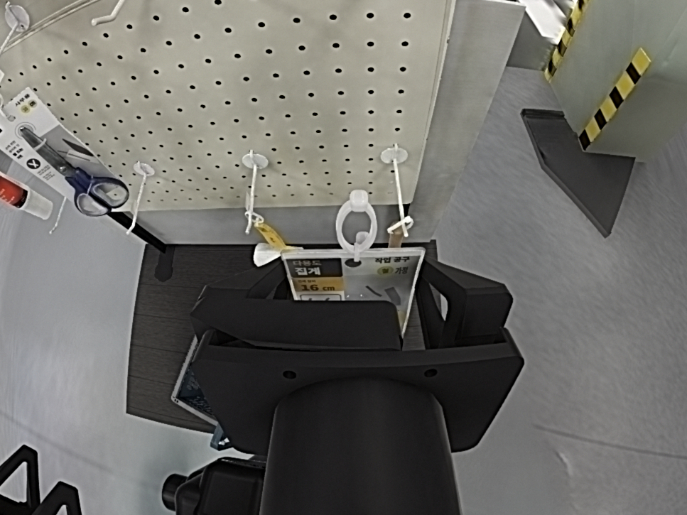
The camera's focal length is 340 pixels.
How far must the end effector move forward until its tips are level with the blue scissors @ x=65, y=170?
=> 9.8 cm
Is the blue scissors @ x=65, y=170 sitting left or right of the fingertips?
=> Left
